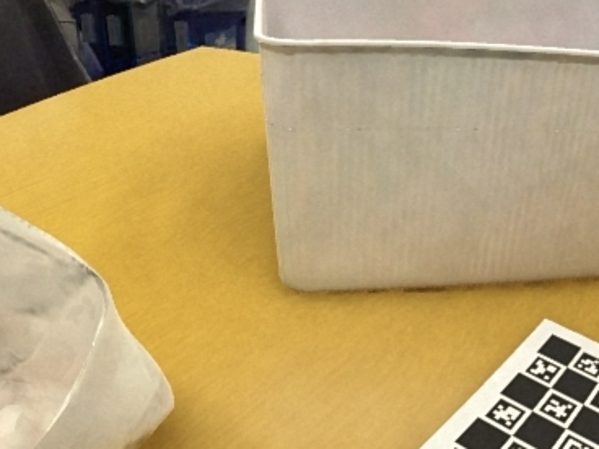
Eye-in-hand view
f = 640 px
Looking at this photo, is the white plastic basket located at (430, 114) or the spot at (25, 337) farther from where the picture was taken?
Farther: the white plastic basket located at (430, 114)
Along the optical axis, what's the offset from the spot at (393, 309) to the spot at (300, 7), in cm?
Looks like 19.4 cm.
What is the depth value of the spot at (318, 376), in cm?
Estimated at 32.8 cm.
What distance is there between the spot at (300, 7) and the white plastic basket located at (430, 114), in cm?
Looks like 28.6 cm.
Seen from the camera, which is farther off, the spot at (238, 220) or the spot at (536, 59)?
The spot at (238, 220), by depth.
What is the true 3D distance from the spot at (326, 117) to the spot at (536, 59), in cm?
approx 12.0 cm
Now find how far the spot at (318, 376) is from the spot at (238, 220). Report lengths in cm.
approx 18.2 cm
